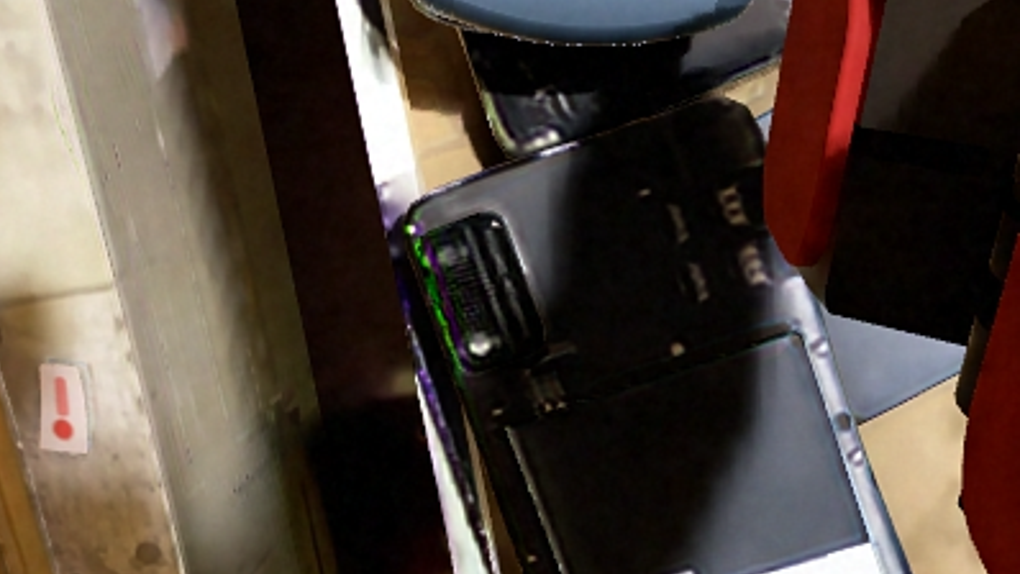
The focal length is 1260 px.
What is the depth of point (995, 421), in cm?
9.0
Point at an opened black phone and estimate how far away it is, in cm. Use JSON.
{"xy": [647, 477], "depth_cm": 24.6}
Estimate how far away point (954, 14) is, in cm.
11.9
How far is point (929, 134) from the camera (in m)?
0.125
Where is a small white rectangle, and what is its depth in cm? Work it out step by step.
Position in the image: (62, 424)
Edges: (62, 364), (62, 451)
Size in the image = 451 - 364 = 87 px
True size ~ 4.7 cm
Distance from the camera = focal length * true size / size in the image = 1260 * 4.7 / 87 = 68.1 cm
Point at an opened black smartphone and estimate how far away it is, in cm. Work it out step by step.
Position in the image: (649, 219)
Edges: (511, 540), (855, 420)
Size in the image = sqrt((855 - 511)**2 + (540 - 420)**2) = 364 px
True size ~ 7.0 cm
Distance from the camera = focal length * true size / size in the image = 1260 * 7.0 / 364 = 24.2 cm
